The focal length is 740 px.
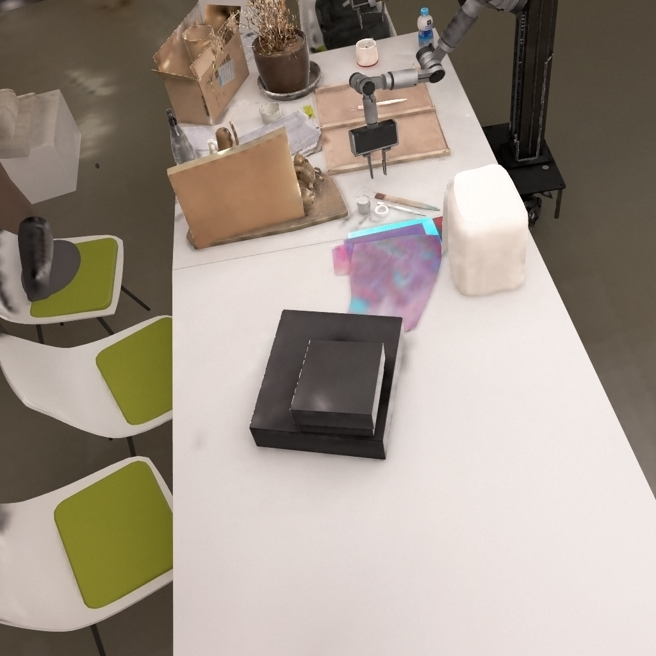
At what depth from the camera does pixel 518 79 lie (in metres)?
2.978

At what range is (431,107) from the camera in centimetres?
287.4

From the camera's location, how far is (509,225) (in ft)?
6.788

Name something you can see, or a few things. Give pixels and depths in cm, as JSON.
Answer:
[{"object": "small black box", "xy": [341, 396], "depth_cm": 184.6}, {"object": "brown relief panel", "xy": [241, 184], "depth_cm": 240.2}, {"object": "plastic drink bottle", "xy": [423, 27], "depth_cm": 301.4}, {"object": "dark brown plant pot", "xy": [287, 59], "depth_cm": 294.4}]

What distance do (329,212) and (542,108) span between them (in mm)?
1070

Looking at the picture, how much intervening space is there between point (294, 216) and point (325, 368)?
82.6 centimetres

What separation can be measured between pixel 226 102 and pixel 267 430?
5.572ft

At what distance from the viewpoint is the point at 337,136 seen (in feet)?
9.417

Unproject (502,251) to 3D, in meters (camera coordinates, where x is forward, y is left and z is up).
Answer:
(2.130, -0.501, 0.220)

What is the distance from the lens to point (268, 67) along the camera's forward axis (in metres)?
2.977

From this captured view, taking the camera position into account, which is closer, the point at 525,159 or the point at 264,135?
the point at 264,135

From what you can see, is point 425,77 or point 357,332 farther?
point 425,77

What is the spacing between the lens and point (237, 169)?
234.9 centimetres

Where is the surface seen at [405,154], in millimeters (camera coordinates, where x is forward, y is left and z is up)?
(2742, -288, 643)

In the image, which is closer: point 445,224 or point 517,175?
point 445,224

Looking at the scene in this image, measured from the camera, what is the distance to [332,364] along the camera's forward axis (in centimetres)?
191.4

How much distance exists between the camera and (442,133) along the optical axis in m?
2.789

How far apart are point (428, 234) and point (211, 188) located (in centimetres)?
72.3
